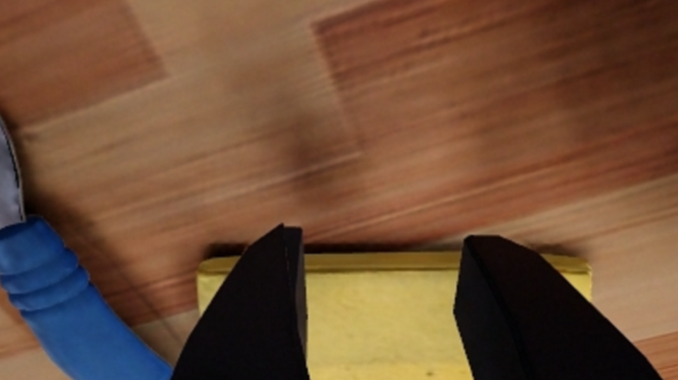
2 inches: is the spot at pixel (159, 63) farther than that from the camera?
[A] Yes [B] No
[A]
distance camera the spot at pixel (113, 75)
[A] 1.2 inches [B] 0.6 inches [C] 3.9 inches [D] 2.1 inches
[C]
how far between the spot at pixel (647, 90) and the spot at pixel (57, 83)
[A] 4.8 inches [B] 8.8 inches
[A]
